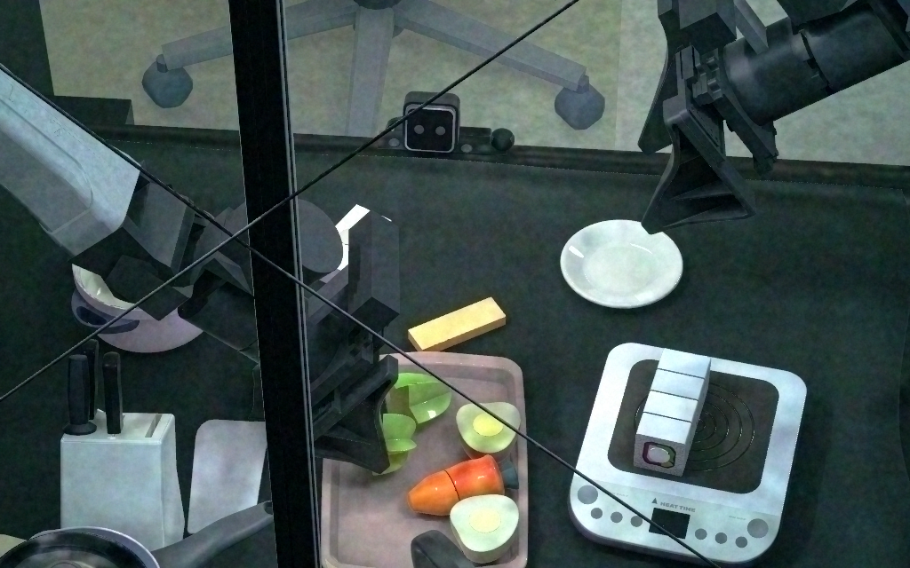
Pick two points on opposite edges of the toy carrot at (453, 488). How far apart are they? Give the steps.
Actual span ~ 8.2 cm
Opposite edges: (408, 504), (515, 468)
Span in pixels = sqrt((515 - 408)**2 + (504 - 468)**2) = 113 px
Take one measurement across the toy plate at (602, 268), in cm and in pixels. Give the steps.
Actual span ~ 9.9 cm
Opposite edges: (560, 264), (683, 264)
Span in pixels = 683 - 560 = 123 px
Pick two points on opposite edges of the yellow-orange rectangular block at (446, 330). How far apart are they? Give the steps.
Actual span ~ 7.7 cm
Opposite edges: (413, 344), (501, 309)
Span in pixels = sqrt((501 - 413)**2 + (344 - 309)**2) = 95 px
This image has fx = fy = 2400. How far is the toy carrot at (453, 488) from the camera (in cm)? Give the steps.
Depth = focal length * actual span / span in pixels = 2400 * 8.2 / 113 = 174.2 cm
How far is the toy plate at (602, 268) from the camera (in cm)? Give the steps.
Depth = focal length * actual span / span in pixels = 2400 * 9.9 / 123 = 193.2 cm
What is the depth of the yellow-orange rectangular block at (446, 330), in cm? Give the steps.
Depth = focal length * actual span / span in pixels = 2400 * 7.7 / 95 = 194.5 cm
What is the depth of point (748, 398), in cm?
180.3
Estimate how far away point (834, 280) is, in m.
1.94
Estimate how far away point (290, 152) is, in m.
1.04
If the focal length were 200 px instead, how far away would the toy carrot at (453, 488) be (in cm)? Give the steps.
Depth = focal length * actual span / span in pixels = 200 * 8.2 / 113 = 14.5 cm
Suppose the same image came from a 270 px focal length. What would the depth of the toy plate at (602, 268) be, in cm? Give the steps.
Depth = focal length * actual span / span in pixels = 270 * 9.9 / 123 = 21.7 cm
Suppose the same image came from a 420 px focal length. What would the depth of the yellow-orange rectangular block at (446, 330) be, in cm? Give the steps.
Depth = focal length * actual span / span in pixels = 420 * 7.7 / 95 = 34.0 cm
